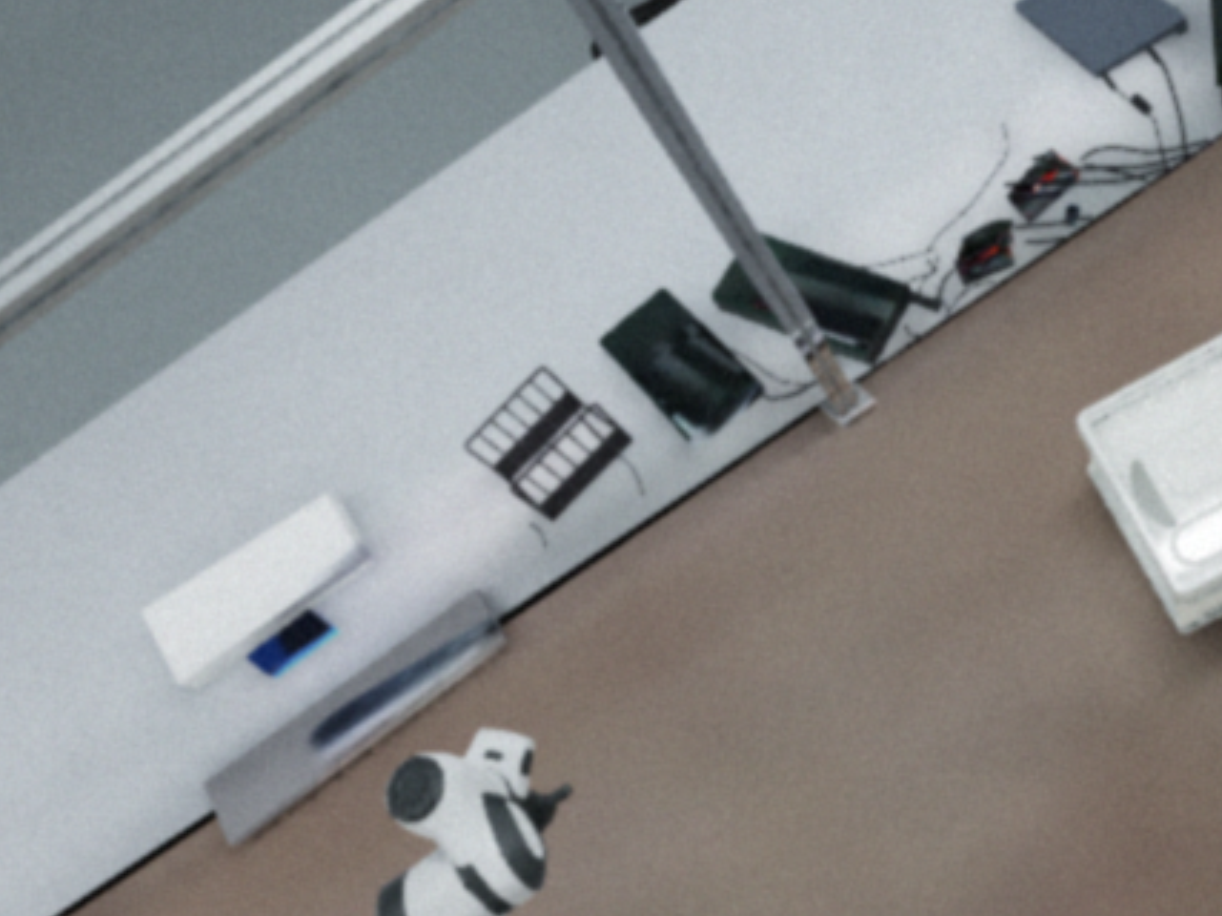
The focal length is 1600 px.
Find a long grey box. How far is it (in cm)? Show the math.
Pixel: (296, 754)
Edges: (217, 815), (494, 617)
Apparent span = √((494 - 217)² + (815 - 617)²) = 340 px
Physical span ≈ 55.1 cm
Distance from the camera = focal length · physical span / apparent span = 1600 · 55.1 / 340 = 259.3 cm
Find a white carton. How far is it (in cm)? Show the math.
Pixel: (273, 585)
Edges: (163, 652), (357, 529)
Apparent span = √((357 - 163)² + (652 - 529)²) = 230 px
Physical span ≈ 38.2 cm
Distance from the camera = focal length · physical span / apparent span = 1600 · 38.2 / 230 = 265.7 cm
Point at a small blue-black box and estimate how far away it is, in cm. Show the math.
Pixel: (310, 622)
Edges: (259, 669), (325, 619)
Apparent span = √((325 - 259)² + (669 - 619)²) = 83 px
Physical span ≈ 13.7 cm
Distance from the camera = focal length · physical span / apparent span = 1600 · 13.7 / 83 = 264.1 cm
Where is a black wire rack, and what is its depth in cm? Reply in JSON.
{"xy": [513, 462], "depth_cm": 253.6}
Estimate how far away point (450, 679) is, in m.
2.493
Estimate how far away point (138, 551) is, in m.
2.723
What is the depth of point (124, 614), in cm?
270.7
